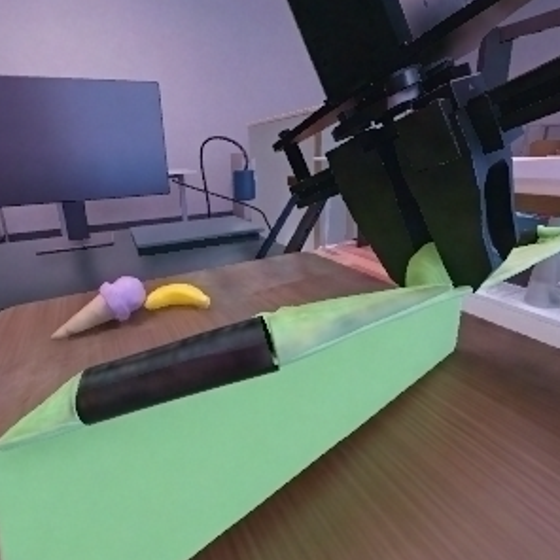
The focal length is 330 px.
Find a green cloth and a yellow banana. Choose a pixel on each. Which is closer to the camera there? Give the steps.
Green cloth: pixel (279, 379), depth: about 14.1 cm
Yellow banana: pixel (171, 294), depth: about 36.3 cm
Depths: 14.1 < 36.3
Closer: green cloth
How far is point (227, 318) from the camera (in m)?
0.336
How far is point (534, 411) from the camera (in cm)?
20.5
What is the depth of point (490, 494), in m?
0.157
